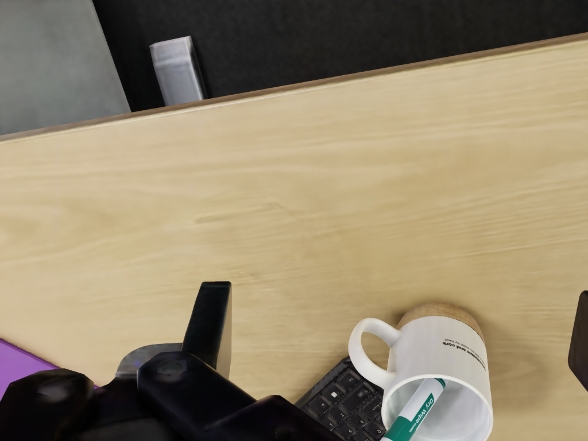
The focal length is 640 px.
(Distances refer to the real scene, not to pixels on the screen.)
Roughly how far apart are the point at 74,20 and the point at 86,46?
0.05 m

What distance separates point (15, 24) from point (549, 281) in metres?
0.94

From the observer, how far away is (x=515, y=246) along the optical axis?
56.0cm

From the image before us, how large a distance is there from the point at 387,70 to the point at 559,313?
269mm

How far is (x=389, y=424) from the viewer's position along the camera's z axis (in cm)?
53.5

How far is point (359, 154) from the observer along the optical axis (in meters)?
0.55

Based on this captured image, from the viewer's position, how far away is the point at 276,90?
55.5 cm

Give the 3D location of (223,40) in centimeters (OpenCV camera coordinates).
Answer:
(-14.6, -37.3, 132.7)

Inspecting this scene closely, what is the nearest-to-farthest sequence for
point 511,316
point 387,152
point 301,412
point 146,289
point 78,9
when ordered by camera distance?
point 301,412 → point 387,152 → point 511,316 → point 146,289 → point 78,9

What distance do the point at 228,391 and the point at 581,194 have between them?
0.49 meters

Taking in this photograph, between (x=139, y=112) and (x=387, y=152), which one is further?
(x=139, y=112)

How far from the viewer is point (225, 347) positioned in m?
0.14

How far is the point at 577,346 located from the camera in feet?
0.52

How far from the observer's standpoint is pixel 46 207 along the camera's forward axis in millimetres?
644

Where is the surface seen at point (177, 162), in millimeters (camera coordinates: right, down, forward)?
(-108, -54, 591)

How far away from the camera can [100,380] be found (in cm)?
73.6

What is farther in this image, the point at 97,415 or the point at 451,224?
the point at 451,224

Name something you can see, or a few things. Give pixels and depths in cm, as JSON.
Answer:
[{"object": "marker", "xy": [411, 418], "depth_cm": 52.6}]
